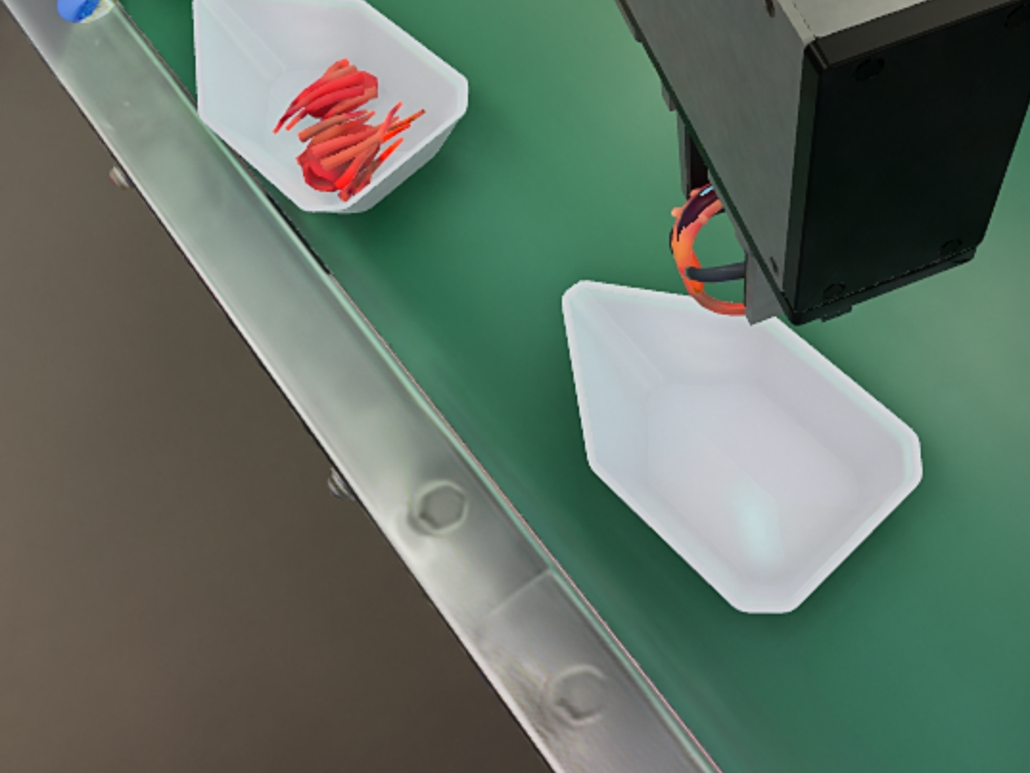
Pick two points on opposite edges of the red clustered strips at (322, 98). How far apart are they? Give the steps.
Real size ≈ 4.4 cm
Edges: (276, 126), (368, 73)
Size in pixels = sqrt((368 - 276)^2 + (126 - 73)^2) = 106 px
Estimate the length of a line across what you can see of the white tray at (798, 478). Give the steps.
Real size ≈ 13.2 cm
Edges: (577, 282), (853, 548)
Size in pixels = sqrt((853 - 577)^2 + (548 - 282)^2) = 383 px
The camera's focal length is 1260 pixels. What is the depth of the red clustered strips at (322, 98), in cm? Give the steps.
Depth = focal length * real size / size in pixels = 1260 * 4.4 / 106 = 52.3 cm
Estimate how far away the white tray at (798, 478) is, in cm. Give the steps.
Depth = focal length * real size / size in pixels = 1260 * 13.2 / 383 = 43.4 cm
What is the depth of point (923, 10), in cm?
19.8
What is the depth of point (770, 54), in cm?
21.4
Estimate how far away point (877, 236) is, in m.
0.245
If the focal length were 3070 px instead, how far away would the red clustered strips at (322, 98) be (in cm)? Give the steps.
Depth = focal length * real size / size in pixels = 3070 * 4.4 / 106 = 127.4 cm
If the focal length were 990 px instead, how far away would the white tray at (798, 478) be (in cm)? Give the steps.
Depth = focal length * real size / size in pixels = 990 * 13.2 / 383 = 34.1 cm
